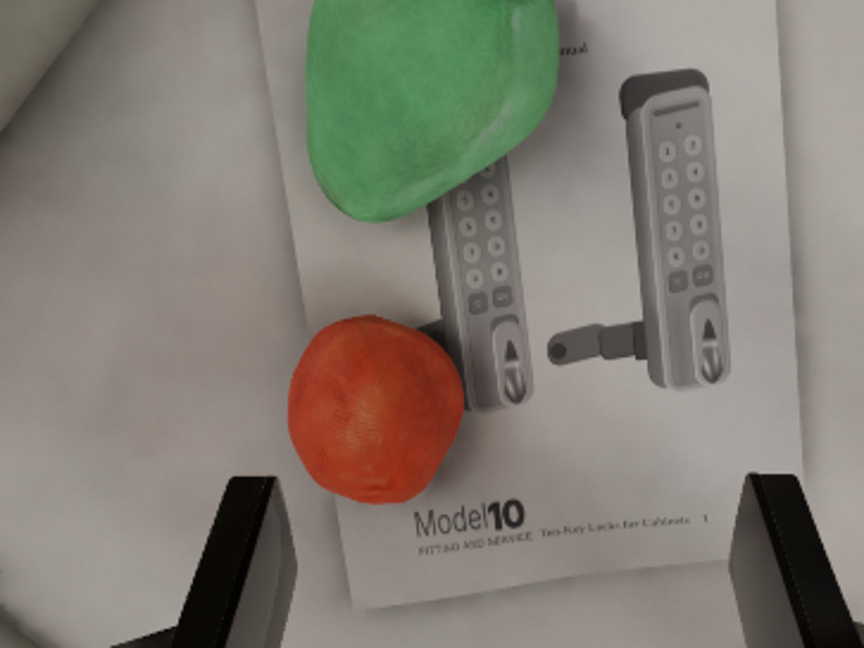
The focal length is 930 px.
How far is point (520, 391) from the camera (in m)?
0.29
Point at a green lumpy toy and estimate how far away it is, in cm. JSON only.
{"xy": [391, 127], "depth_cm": 22.4}
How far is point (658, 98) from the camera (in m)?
0.28
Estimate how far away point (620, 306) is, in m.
0.29
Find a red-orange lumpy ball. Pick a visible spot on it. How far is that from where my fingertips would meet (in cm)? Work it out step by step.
Where the fingertips would meet: at (515, 486), depth ≈ 14.5 cm
Red-orange lumpy ball: at (384, 420), depth ≈ 24.8 cm
Forward = object depth - fingertip depth = 24.8 - 14.5 = 10.3 cm
Right of the fingertips ≈ -3.4 cm
Down from the fingertips ≈ -0.1 cm
Total distance = √(forward² + right² + down²) = √(10.3² + (-3.4)² + (-0.1)²) = 10.8 cm
